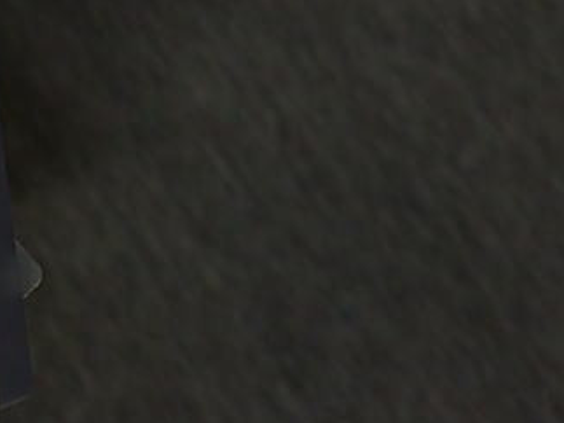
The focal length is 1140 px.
How much distance separates the camera from the spot at [367, 402]? Answer in millimeters. Just the number.
Answer: 246
Determine whether the spot at [346, 156] is located at a distance greater than 500 mm from the camera.
Answer: no
Give me the range from the camera to the spot at [538, 53]. Answer in millimeters. Just the number.
Answer: 250
What's the depth to the spot at [271, 352]? Answer in millimeters. Just the number.
Answer: 247
What is the distance between the camera and the spot at [402, 193]? Answer in millimeters. Just the number.
Answer: 248
For this image, is the spot at [105, 254] less than 200 mm away from the camera?
Answer: no
I need to know if the spot at [538, 224] is closer than 190 mm to the camera.
Answer: no
Let me check the distance from the spot at [105, 254] to the spot at [271, 352]. Answer in millimeters. Just the number.
Answer: 42
